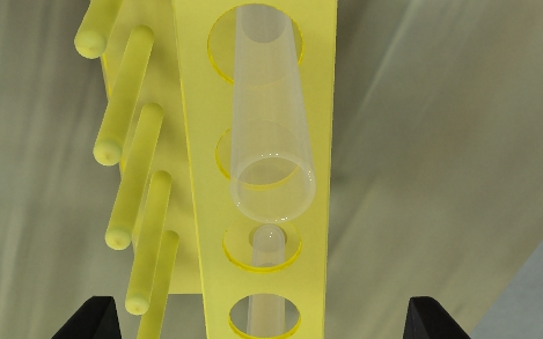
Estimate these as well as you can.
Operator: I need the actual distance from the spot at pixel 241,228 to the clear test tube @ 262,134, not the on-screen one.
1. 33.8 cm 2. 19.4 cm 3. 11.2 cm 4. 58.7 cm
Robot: 2
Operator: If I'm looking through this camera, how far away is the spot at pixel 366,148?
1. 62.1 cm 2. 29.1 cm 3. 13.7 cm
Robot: 2
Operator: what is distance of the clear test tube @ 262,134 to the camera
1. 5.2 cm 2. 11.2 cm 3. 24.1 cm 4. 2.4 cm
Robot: 2
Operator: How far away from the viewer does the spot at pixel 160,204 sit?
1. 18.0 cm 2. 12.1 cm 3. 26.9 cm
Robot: 3
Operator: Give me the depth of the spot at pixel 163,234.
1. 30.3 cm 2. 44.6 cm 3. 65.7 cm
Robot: 1
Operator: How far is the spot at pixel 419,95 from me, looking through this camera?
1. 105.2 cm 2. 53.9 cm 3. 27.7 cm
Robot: 3
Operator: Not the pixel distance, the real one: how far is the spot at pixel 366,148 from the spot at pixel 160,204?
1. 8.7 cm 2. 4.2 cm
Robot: 1
